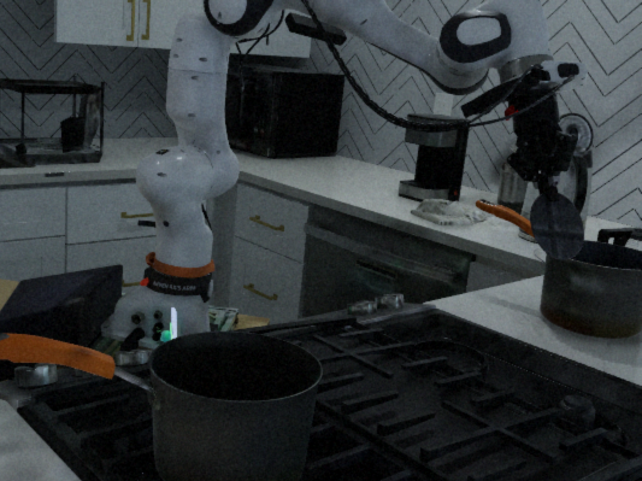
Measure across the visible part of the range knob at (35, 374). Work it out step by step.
True span ≈ 5.3 cm
Opposite edges: (14, 374), (57, 374)
Span in pixels = 57 − 14 = 43 px
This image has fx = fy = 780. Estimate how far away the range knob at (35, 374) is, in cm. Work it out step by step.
Depth = focal length × true span ÷ span in pixels = 780 × 5.3 ÷ 43 = 96.1 cm
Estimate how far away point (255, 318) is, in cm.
186.9
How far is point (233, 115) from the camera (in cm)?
300.9
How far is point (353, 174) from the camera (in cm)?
276.0
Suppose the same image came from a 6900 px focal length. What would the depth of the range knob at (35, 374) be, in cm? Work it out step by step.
Depth = focal length × true span ÷ span in pixels = 6900 × 5.3 ÷ 43 = 850.5 cm
